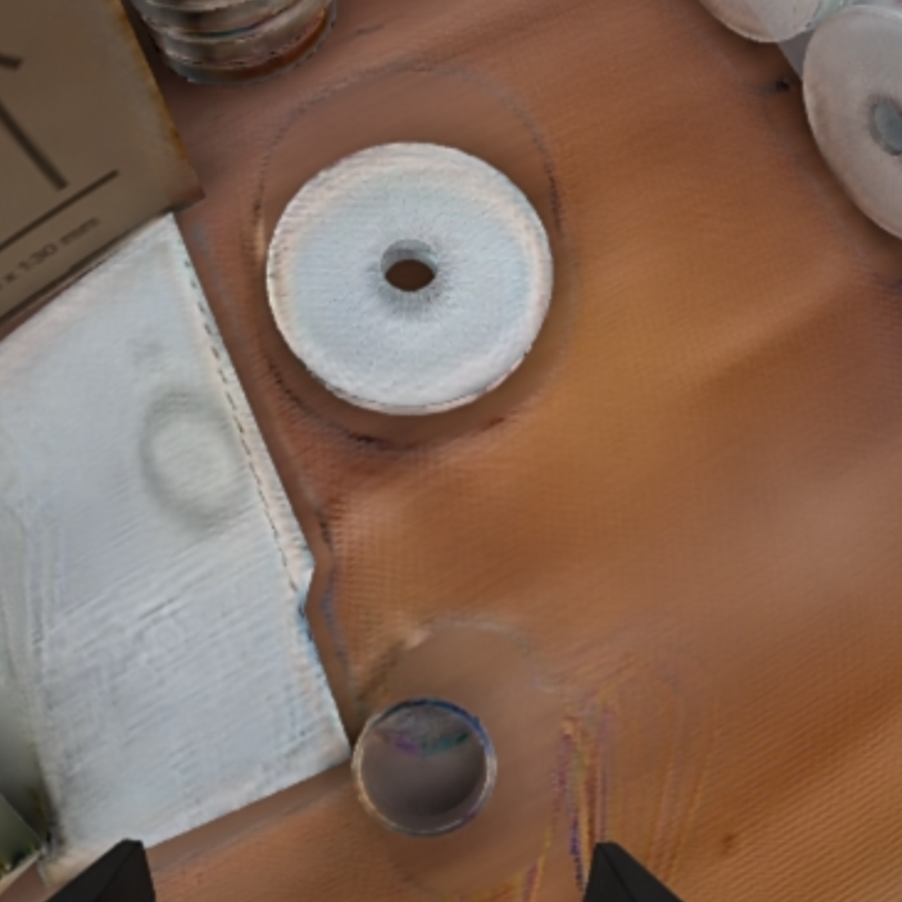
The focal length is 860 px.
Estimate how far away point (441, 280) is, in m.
0.17
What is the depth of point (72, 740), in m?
0.17
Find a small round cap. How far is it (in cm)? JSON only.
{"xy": [404, 789], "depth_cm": 16.5}
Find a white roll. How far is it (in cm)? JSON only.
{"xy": [858, 40], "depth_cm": 14.0}
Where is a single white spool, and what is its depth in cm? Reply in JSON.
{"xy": [453, 213], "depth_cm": 16.6}
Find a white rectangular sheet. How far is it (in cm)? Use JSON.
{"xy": [80, 668], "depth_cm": 17.0}
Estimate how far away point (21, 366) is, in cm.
17.6
